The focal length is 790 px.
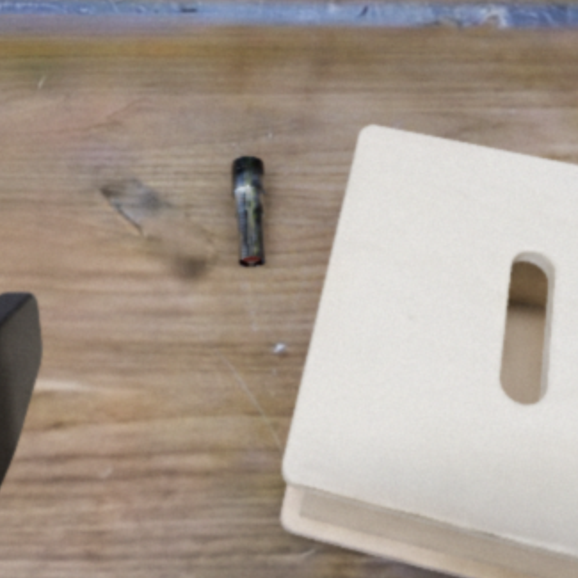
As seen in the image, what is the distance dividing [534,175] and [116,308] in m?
0.216

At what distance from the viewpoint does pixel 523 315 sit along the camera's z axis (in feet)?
1.325

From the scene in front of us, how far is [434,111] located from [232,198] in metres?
0.134

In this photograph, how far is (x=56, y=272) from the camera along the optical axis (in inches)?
16.41

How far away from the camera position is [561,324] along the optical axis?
0.959 feet

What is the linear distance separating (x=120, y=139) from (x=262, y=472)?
20.5 centimetres

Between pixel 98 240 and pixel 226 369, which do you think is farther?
pixel 98 240

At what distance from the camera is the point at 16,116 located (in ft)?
1.500

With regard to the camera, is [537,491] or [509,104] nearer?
[537,491]

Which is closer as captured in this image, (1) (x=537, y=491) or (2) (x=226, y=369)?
(1) (x=537, y=491)

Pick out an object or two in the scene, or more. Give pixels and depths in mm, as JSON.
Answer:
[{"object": "light wooden box", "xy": [459, 344], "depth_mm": 288}]

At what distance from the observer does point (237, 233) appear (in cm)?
41.9

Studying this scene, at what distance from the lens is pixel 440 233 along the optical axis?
30.6 centimetres

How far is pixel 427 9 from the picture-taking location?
50.0 centimetres

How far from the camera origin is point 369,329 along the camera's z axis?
0.949 ft

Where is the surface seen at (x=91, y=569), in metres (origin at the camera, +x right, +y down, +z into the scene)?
(-0.086, 0.121, 0.360)

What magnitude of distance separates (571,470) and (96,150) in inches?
11.96

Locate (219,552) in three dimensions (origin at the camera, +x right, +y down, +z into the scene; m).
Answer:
(-0.031, 0.115, 0.364)
